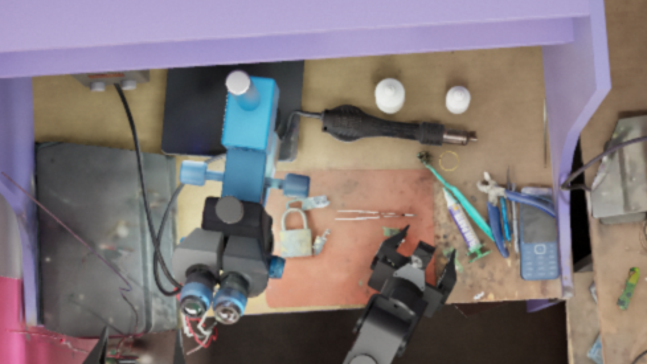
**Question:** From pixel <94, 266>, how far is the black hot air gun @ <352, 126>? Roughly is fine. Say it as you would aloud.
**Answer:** Forty-three centimetres

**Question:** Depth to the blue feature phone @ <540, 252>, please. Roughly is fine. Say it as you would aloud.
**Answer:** Two hundred fifty-six centimetres

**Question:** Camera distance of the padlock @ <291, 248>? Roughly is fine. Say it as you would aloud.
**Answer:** Two hundred fifty-seven centimetres

